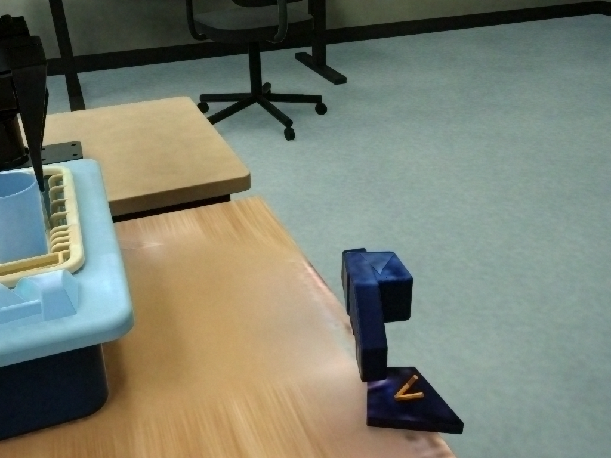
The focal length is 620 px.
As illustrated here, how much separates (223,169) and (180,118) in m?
0.228

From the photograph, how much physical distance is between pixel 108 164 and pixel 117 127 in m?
0.147

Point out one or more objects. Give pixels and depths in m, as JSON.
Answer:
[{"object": "blue clamp", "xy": [406, 404], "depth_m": 0.399}]

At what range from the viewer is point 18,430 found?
388 millimetres

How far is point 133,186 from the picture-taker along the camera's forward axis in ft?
2.573

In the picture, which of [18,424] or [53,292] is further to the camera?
[18,424]

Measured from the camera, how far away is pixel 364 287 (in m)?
0.408

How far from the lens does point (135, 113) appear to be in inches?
40.72

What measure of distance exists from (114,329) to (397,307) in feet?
0.615

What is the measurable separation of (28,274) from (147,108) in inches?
27.81

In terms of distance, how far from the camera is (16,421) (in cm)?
38.4

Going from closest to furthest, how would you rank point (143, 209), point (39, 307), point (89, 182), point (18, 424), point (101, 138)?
point (39, 307), point (18, 424), point (89, 182), point (143, 209), point (101, 138)

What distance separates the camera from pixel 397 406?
1.304ft

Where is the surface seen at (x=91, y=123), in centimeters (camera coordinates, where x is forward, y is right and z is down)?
(99.5, -34.4, -16.9)

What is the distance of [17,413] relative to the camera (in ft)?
1.251

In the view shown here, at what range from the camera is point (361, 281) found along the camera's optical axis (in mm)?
412

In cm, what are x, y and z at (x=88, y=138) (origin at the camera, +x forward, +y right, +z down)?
(94.0, -33.0, -13.8)

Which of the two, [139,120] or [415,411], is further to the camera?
[139,120]
